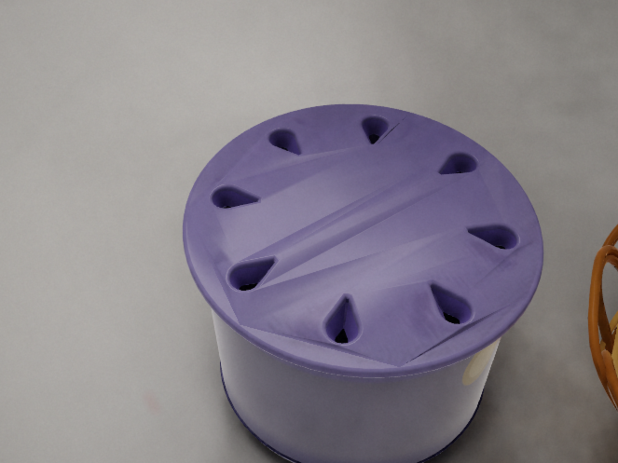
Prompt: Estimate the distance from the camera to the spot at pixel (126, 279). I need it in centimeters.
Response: I'd estimate 26.3 centimeters.

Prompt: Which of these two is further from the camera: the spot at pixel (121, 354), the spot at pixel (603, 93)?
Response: The spot at pixel (603, 93) is the more distant one.

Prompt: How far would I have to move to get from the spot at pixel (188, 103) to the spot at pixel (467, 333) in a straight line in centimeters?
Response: The distance is about 15.8 centimeters.

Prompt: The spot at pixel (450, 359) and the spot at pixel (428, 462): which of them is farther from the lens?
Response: I'd go with the spot at pixel (428, 462).

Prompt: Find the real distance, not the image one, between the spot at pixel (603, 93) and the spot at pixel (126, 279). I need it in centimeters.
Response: I get 17.0 centimeters.

